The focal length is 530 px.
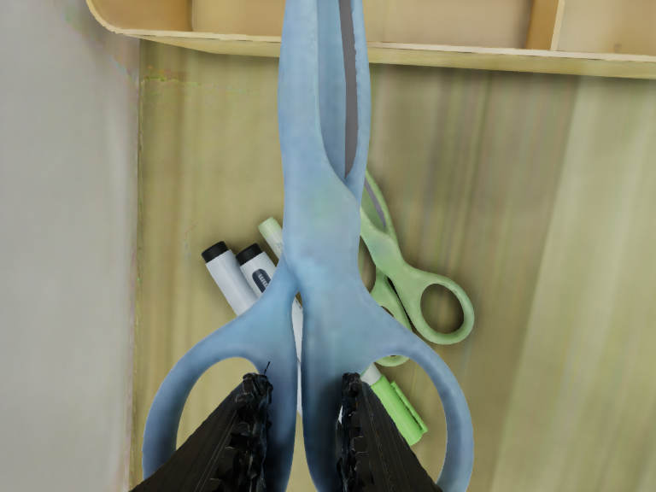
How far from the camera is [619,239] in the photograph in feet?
0.806

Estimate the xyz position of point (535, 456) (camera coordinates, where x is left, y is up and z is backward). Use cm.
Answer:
(-10.9, -11.1, -27.7)

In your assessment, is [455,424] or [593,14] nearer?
[455,424]

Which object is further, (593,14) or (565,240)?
(565,240)

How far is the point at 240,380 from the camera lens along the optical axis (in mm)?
309

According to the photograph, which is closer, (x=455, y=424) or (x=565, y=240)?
(x=455, y=424)

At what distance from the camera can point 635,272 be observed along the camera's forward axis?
24.7 cm

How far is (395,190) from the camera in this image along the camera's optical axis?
0.265 m

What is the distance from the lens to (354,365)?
0.099m

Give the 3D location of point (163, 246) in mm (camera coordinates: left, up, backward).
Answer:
(94, 0, -302)

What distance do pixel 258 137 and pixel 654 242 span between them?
0.649 feet

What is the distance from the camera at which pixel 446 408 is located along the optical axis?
10.0 centimetres

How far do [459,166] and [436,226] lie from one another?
3.2 centimetres

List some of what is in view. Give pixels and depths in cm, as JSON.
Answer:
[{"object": "green scissors", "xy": [389, 260], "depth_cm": 26.3}, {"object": "blue scissors", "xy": [319, 141], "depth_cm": 10.4}]

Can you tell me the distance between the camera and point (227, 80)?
0.273 metres

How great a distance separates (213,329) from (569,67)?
0.732 ft

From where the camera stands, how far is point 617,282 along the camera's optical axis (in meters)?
0.250

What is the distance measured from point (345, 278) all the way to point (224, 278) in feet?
0.618
